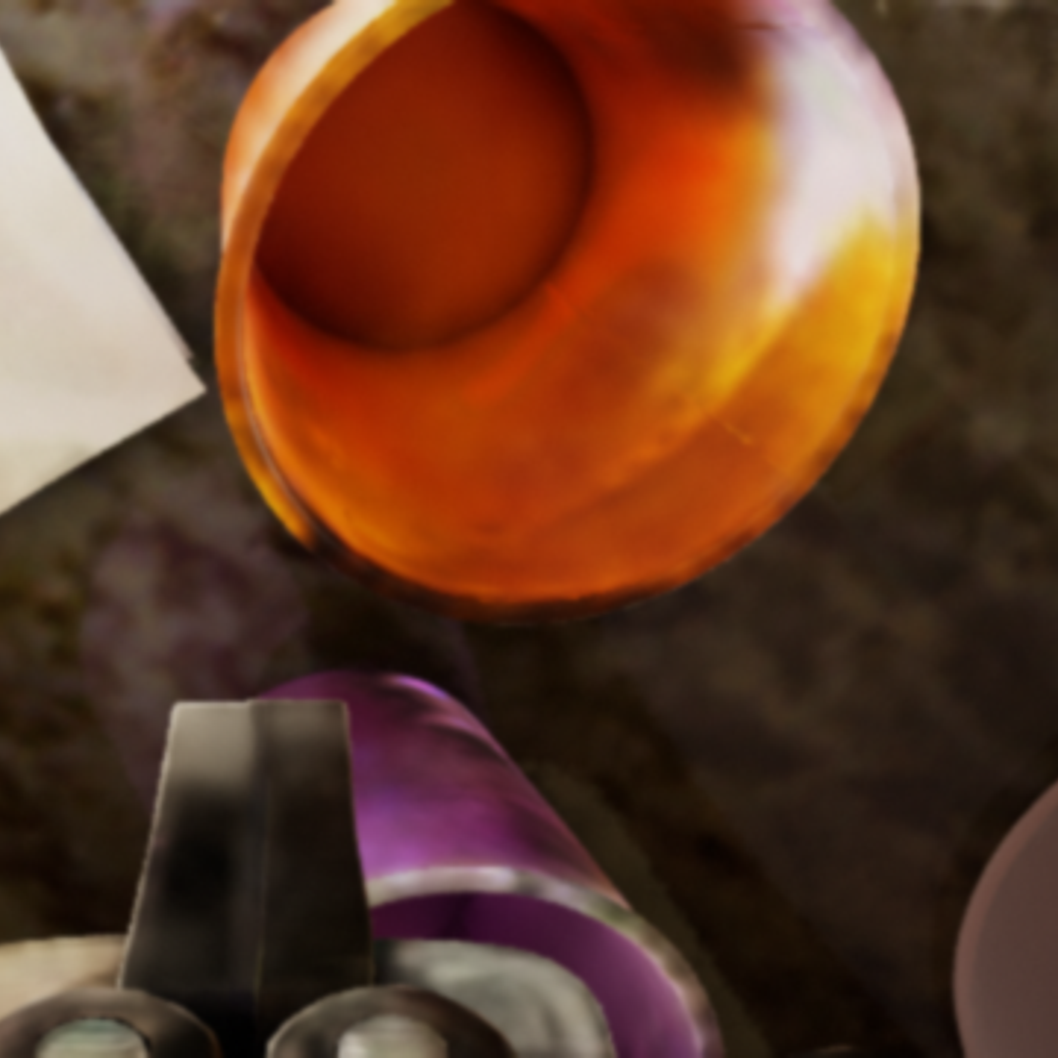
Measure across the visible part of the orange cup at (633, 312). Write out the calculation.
True size ≈ 8.1 cm
Edges: (214, 312), (907, 312)
Size in pixels = 907 − 214 = 693 px
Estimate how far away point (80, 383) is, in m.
0.286
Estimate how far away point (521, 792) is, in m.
0.276
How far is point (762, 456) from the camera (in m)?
0.229
